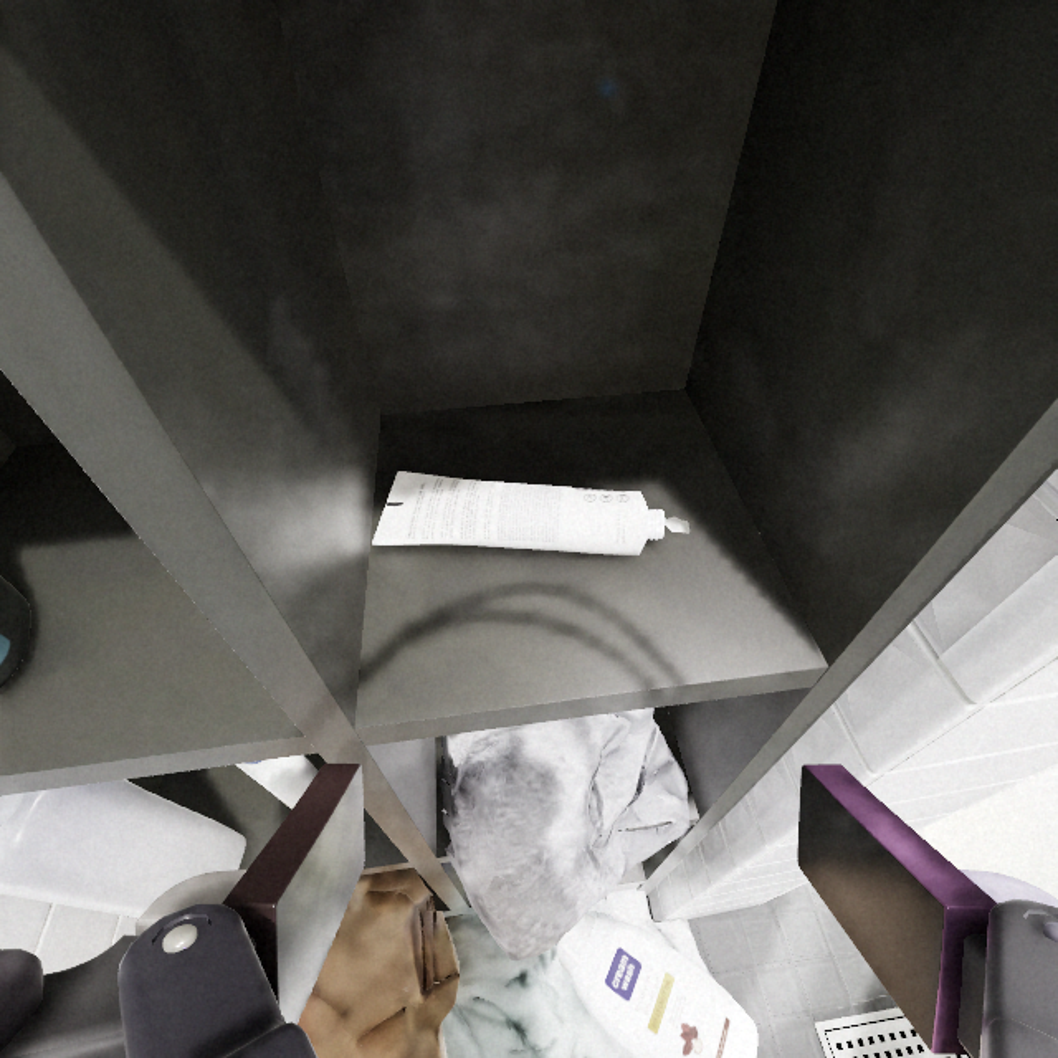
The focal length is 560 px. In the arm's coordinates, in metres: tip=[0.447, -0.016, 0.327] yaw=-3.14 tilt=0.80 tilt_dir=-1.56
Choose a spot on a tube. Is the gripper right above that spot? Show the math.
Tube: at (438, 516)
Going straight down, the gripper lands at: (549, 928)
Gap right in the image ≈ -0.054 m
Gap up in the image ≈ 0.139 m
Image right, in the arm's axes = (cos(yaw), sin(yaw)) = (cos(-3.14), sin(-3.14)) = (-1.000, -0.002)
Image up, in the arm's axes = (-sin(yaw), cos(yaw)) = (0.002, -1.000)
Move = gap right × image right + gap up × image up = -0.054 × (-1.000, -0.002) + 0.139 × (0.002, -1.000) = (0.054, -0.139) m
New position = tip + move = (0.447, -0.016) + (0.054, -0.139) = (0.501, -0.155) m
Length of the move = √(0.054² + (-0.139)²) = 0.149 m
Lined up (within 0.02 m)? 0.149 ≥ 0.02, so no
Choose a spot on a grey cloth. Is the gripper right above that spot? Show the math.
Grey cloth: at (562, 830)
Going straight down, the gripper lands at: (549, 928)
Gap right in the image ≈ 0.009 m
Gap up in the image ≈ 0.044 m
Image right, in the arm's axes = (cos(yaw), sin(yaw)) = (cos(-3.14), sin(-3.14)) = (-1.000, -0.002)
Image up, in the arm's axes = (-sin(yaw), cos(yaw)) = (0.002, -1.000)
Move = gap right × image right + gap up × image up = 0.009 × (-1.000, -0.002) + 0.044 × (0.002, -1.000) = (-0.009, -0.044) m
New position = tip + move = (0.447, -0.016) + (-0.009, -0.044) = (0.438, -0.060) m
Length of the move = √((-0.009)² + (-0.044)²) = 0.045 m
Lined up (within 0.02 m)? 0.045 ≥ 0.02, so no
